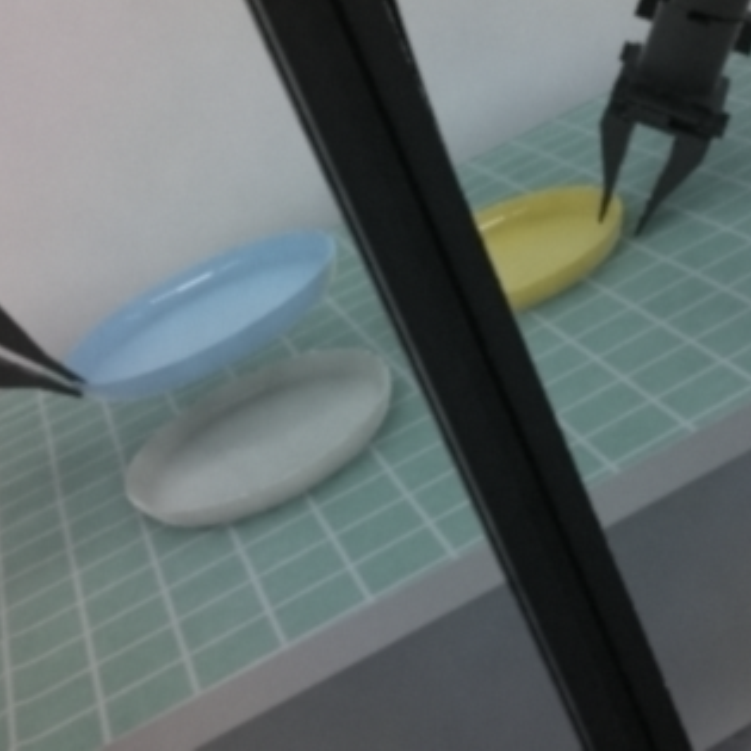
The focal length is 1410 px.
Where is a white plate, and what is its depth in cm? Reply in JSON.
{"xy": [282, 401], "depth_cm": 96.0}
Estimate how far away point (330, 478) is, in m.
0.840
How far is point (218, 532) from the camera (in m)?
0.832
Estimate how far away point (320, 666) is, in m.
0.705
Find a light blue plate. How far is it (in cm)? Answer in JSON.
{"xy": [187, 320], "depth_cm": 89.9}
